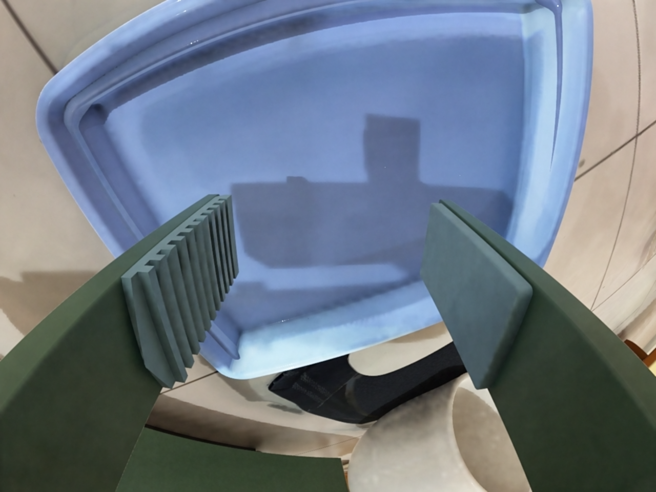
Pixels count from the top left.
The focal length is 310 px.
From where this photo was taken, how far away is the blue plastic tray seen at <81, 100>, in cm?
8.5 cm
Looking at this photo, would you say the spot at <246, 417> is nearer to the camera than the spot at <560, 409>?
no
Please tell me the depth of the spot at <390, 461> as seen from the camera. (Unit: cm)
29.7 cm
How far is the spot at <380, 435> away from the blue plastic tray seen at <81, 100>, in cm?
43.7 cm
